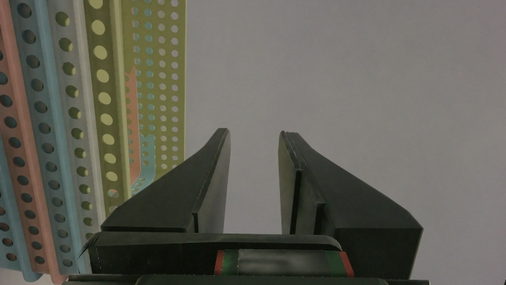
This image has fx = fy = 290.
How far forward must the end effector still travel before its fingertips draw even with the blue container at pixel (62, 172), in inches?
Roughly 1.9 inches.
How far forward must the end effector still travel before its fingertips draw even with the pink container at pixel (12, 68), in inches?
Roughly 1.8 inches.
How far forward must the end effector still travel before its fingertips draw even with the white container at pixel (89, 125), in inches?
Roughly 2.0 inches.
How far forward must the end effector still travel before its fingertips draw even with the green container at pixel (101, 19), in inches?
Roughly 2.2 inches.
How far forward must the end effector still travel before its fingertips draw even with the surface at (48, 145), in inches?
Roughly 2.2 inches.
How far forward must the end effector still travel before its fingertips draw even with the surface at (77, 198), in inches?
Roughly 2.2 inches.
In the direction the gripper is pointing, how far off is the surface at (14, 233), in inches?
Roughly 1.8 inches.
